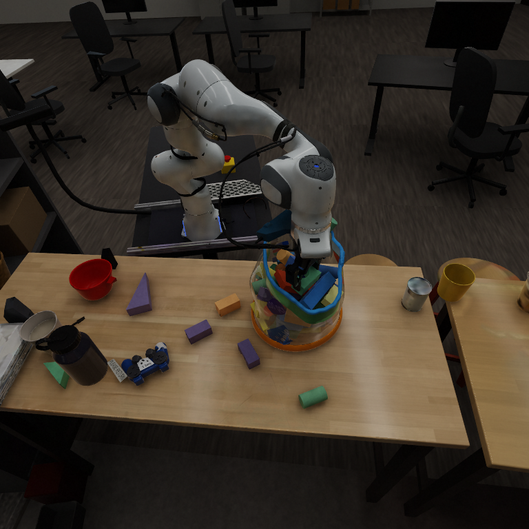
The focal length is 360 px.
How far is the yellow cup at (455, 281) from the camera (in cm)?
116.3
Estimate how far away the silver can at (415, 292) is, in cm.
117.3
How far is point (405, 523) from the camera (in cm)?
157.8
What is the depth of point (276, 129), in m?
0.824
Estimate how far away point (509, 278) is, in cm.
161.8
